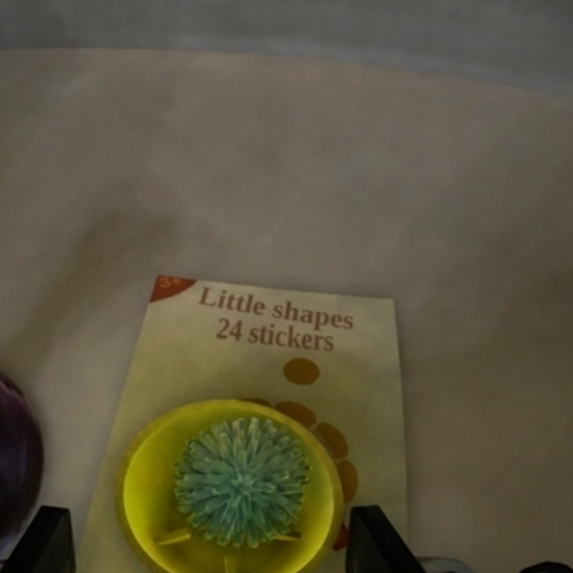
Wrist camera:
[request] The spiky ball near 231,475 or the spot at 30,236, farther from camera?
[reply] the spot at 30,236
[request] The spot at 440,348 or the spot at 215,16, farther from camera?
[reply] the spot at 215,16
[request] The spot at 374,326 or the spot at 229,492, farther from camera?
[reply] the spot at 374,326
[request] The spot at 222,314 or the spot at 136,180, farther from camera?
[reply] the spot at 136,180
[request] How far would I have to move to get from the spiky ball near 231,475 to the spot at 30,236 in a straight line?
[reply] about 0.162 metres
